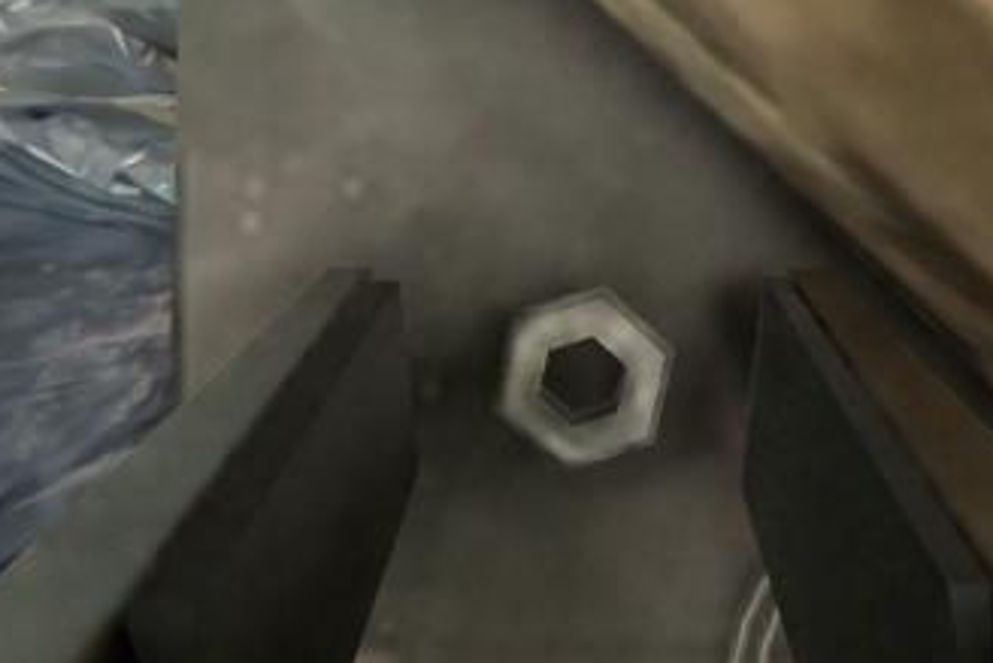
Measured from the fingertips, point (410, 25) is two inches away.
